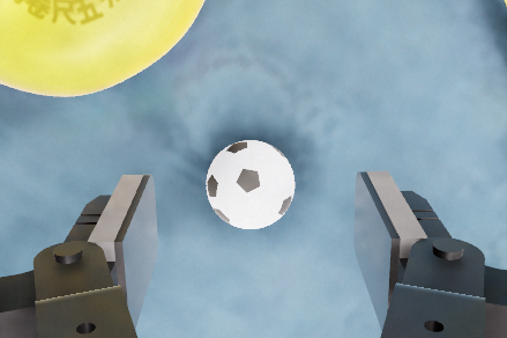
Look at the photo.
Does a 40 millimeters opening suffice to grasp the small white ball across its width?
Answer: Yes
